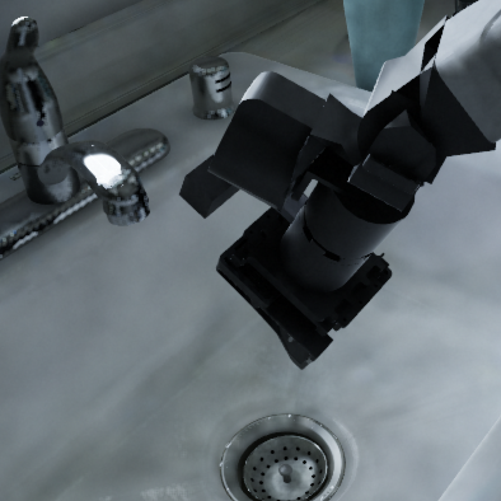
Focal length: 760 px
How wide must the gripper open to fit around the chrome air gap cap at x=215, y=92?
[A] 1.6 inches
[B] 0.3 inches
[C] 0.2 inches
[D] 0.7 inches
A
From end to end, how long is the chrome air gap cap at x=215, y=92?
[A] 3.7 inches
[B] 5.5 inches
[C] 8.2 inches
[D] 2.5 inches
D
